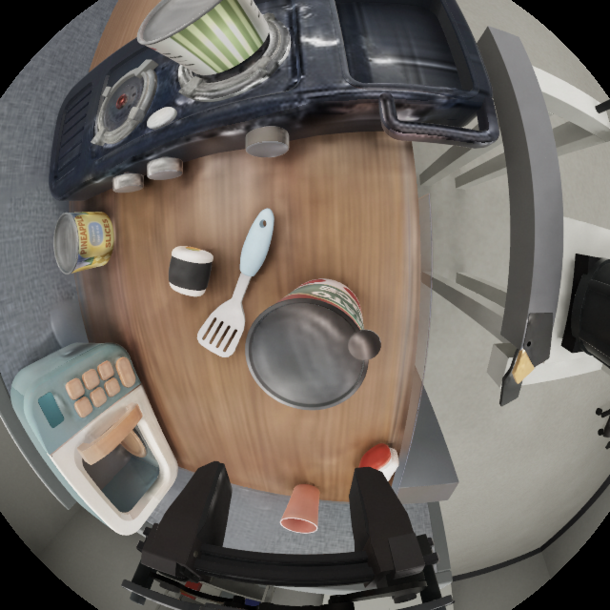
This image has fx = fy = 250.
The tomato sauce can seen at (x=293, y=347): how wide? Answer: 6.8 cm.
